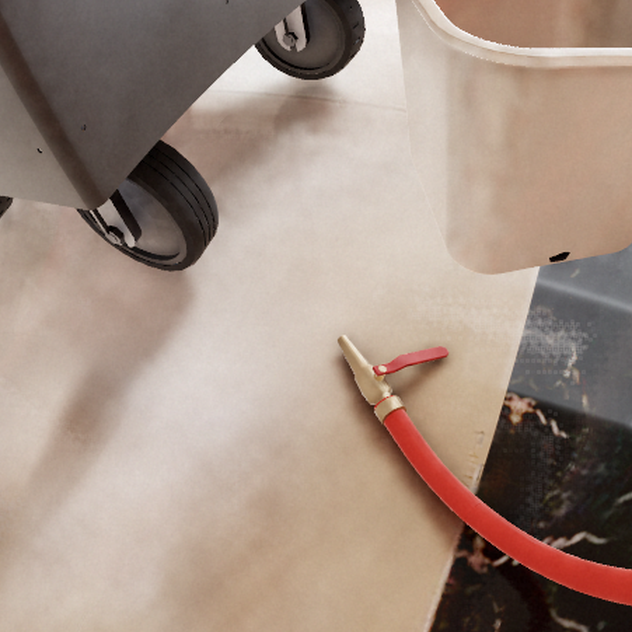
The Euclidean distance from the brass nozzle seen at x=366, y=377 to the off-white rectangular bucket seen at x=592, y=25 measures 363mm.
The spot at x=102, y=69 appears at a camera distance of 300mm.
In the comparison between the brass nozzle seen at x=366, y=377 and the spot at x=416, y=63, the closer to the camera is the spot at x=416, y=63.
Of the off-white rectangular bucket seen at x=592, y=25 and the spot at x=527, y=194, the more remote from the camera is the off-white rectangular bucket seen at x=592, y=25.
Of the spot at x=562, y=138 and the spot at x=604, y=83, the camera is farther from the spot at x=562, y=138.
From the viewpoint of this photo, the spot at x=547, y=88 is 228mm away.
